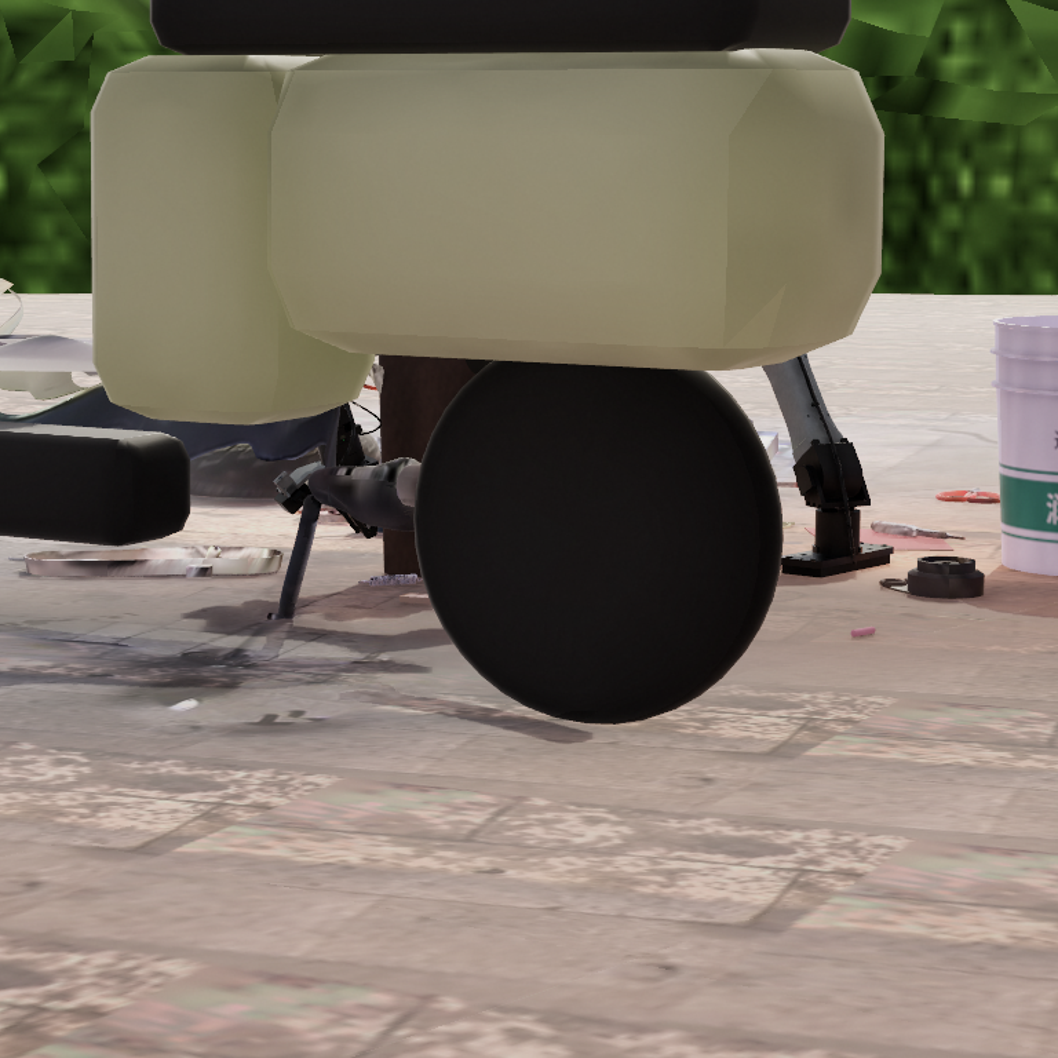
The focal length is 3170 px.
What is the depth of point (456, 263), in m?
3.148
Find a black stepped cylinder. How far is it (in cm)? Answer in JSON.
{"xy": [945, 579], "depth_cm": 413.2}
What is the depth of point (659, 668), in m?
3.206
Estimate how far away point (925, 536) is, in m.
4.686
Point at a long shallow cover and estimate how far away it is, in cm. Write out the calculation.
Position in the image: (181, 558)
Edge pixels: (24, 561), (282, 561)
Apparent size = 282 - 24 = 258 px
Physical size: about 35.2 cm
Distance from the camera = focal length * physical size / apparent size = 3170 * 35.2 / 258 = 432.5 cm
